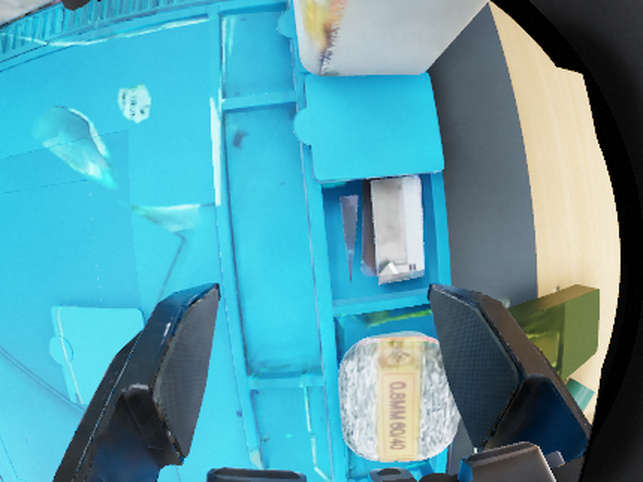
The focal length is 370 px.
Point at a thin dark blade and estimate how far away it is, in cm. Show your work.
Pixel: (352, 205)
Edges: (349, 196), (349, 272)
Size in pixels = 272 - 196 = 76 px
Real size ≈ 2.8 cm
Depth = focal length × real size / size in pixels = 370 × 2.8 / 76 = 13.6 cm
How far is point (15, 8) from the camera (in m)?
0.122
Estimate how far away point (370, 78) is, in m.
0.126
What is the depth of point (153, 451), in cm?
6.2
